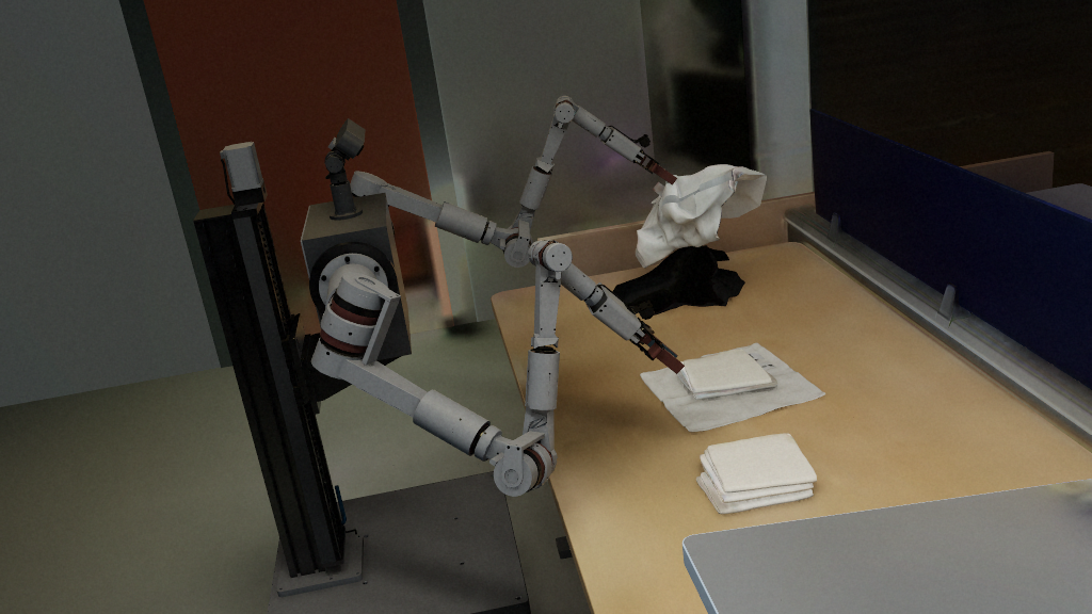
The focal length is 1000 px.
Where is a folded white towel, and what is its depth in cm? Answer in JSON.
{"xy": [747, 468], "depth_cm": 175.6}
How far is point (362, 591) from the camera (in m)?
2.21
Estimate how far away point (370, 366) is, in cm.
172.1
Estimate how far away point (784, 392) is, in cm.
205.8
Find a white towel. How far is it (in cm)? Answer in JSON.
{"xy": [728, 411], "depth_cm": 201.7}
